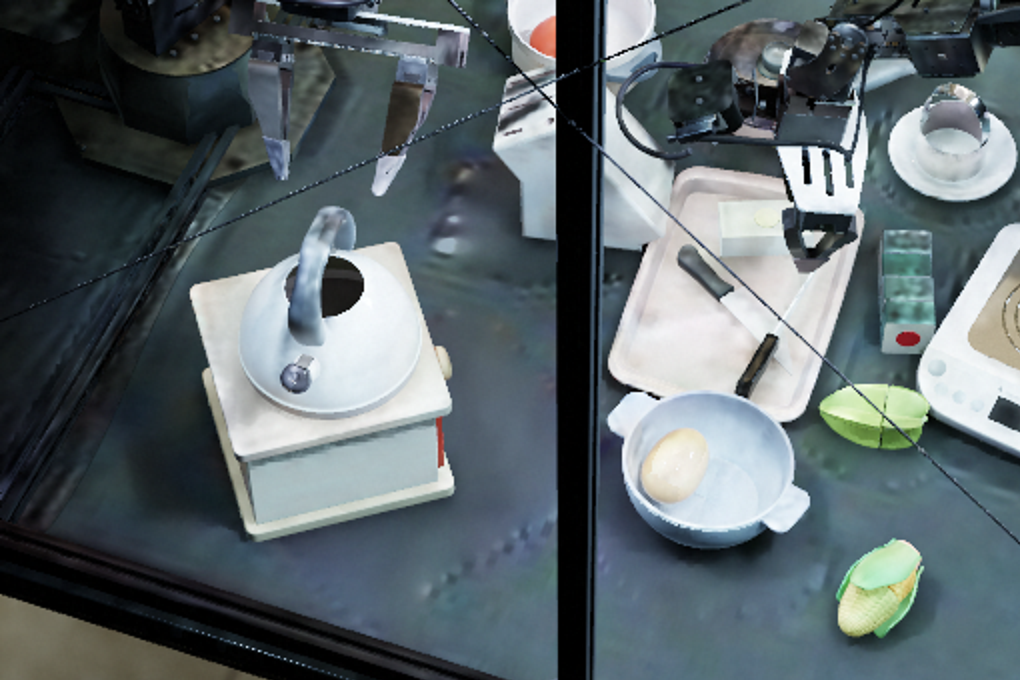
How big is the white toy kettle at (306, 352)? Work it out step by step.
True size ≈ 12.1 cm
Edges: (262, 397), (389, 270)
Apparent size = √((389 − 262)² + (397 − 270)²) = 180 px
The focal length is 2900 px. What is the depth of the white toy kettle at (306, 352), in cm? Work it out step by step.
Depth = focal length × true size / apparent size = 2900 × 12.1 / 180 = 194.9 cm
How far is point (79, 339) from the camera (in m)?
2.111
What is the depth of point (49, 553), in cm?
198.1
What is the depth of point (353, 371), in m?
1.918
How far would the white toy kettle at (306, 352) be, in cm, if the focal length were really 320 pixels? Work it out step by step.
Depth = focal length × true size / apparent size = 320 × 12.1 / 180 = 21.5 cm
